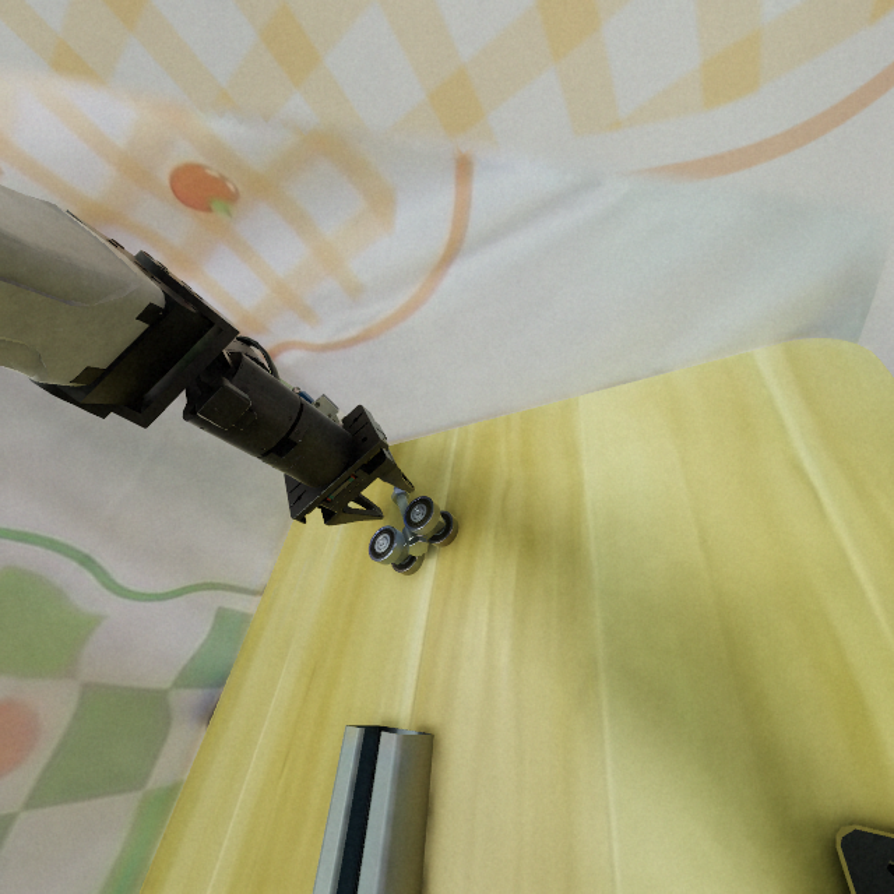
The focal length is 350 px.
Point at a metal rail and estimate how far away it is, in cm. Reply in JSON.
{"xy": [389, 836], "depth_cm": 20.7}
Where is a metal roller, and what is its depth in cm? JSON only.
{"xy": [402, 549], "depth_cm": 33.6}
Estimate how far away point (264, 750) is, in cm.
33.2
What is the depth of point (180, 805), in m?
0.350
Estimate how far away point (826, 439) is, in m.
0.229
